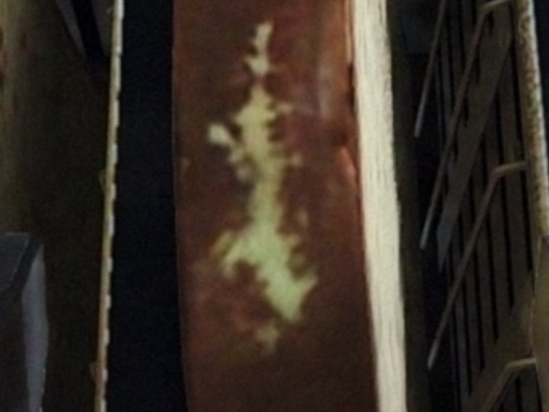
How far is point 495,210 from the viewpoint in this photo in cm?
22.1

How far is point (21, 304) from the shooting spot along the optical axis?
0.346 ft

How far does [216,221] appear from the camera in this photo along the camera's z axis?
135 mm

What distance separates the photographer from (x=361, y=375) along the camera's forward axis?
5.27 inches

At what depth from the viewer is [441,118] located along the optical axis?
0.934 ft

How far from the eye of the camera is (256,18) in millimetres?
138

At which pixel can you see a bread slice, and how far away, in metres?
[272,13], 0.138 metres

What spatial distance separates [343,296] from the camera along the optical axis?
0.436ft

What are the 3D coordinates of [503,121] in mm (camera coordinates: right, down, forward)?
(34, -12, 212)

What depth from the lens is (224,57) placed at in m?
0.137

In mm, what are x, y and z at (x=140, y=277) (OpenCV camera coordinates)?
(-16, 8, 168)
